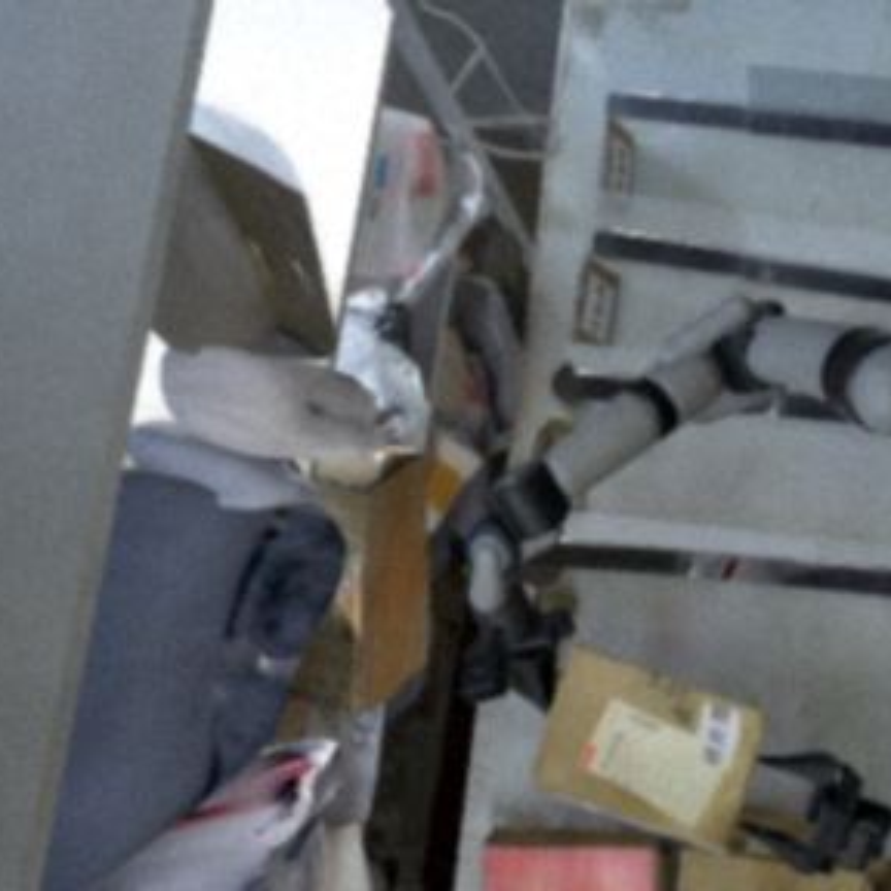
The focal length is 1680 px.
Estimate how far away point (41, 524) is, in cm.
101.2
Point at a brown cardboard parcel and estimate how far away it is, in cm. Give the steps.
Pixel: (589, 756)
Edges: (547, 714), (751, 782)
Apparent size = sqrt((751 - 547)^2 + (782 - 714)^2) = 215 px
Actual size: about 21.0 cm
Distance = focal length * actual size / apparent size = 1680 * 21.0 / 215 = 164.1 cm
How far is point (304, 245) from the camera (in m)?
1.459
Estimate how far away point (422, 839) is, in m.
2.200
